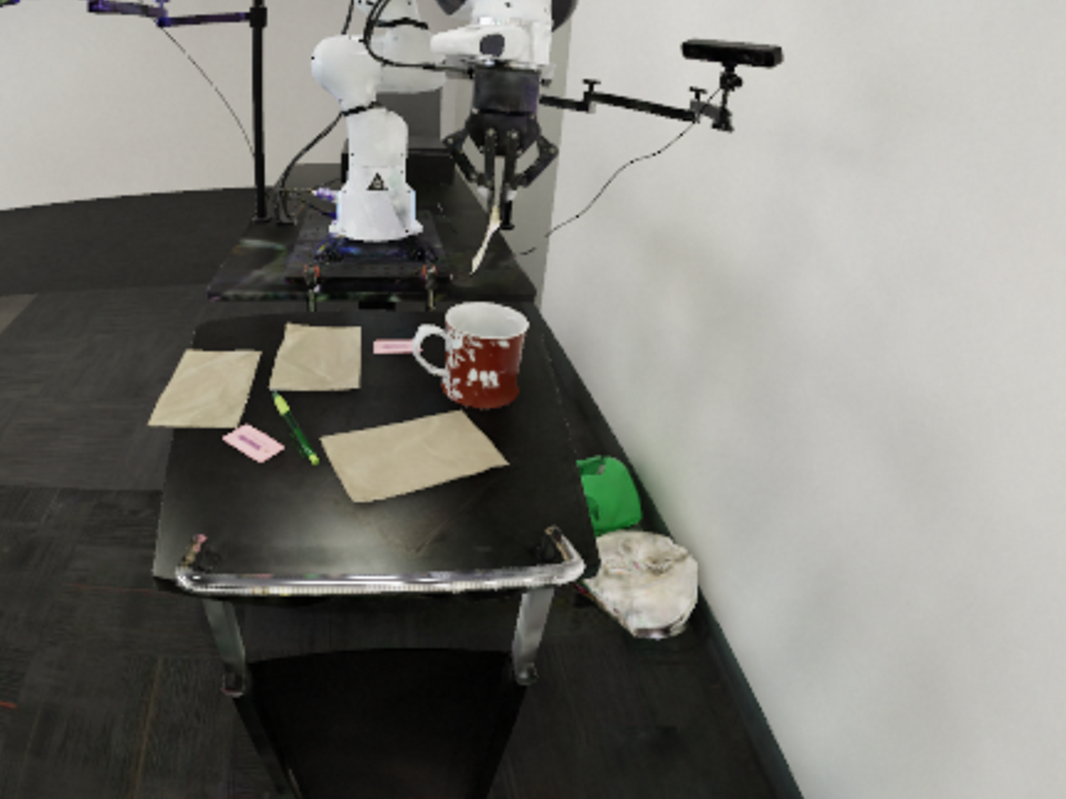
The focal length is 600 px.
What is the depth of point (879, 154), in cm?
83.2
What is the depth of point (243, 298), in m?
1.002
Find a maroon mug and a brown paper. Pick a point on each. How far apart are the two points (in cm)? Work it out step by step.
Maroon mug: pixel (478, 382), depth ≈ 66.3 cm
Brown paper: pixel (411, 446), depth ≈ 60.6 cm
Gap across the image ≈ 9.6 cm
Depth gap = 66.3 − 60.6 = 5.7 cm
Distance = √(gap across the image² + depth gap²) = √(9.6² + 5.7²) = 11.2 cm
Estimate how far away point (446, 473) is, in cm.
57.1
